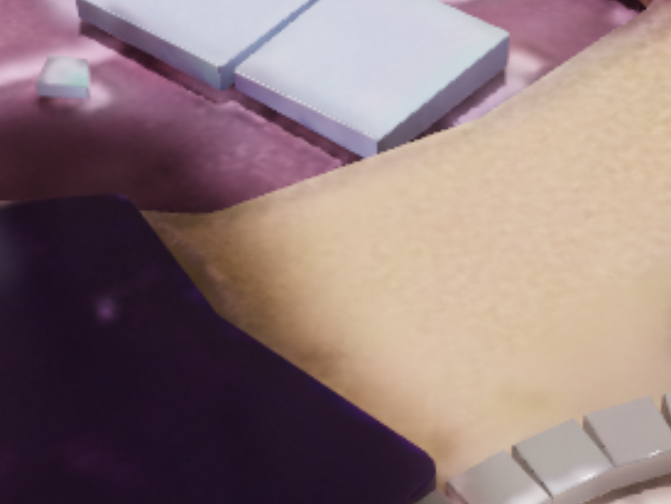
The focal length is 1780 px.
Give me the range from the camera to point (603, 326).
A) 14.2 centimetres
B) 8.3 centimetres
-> A
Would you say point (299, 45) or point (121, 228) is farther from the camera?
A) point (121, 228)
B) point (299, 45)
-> B
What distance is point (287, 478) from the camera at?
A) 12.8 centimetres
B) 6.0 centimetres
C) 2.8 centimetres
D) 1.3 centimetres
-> A
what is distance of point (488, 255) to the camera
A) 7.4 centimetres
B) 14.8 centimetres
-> B
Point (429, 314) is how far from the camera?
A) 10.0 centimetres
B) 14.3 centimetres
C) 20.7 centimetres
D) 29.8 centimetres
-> B
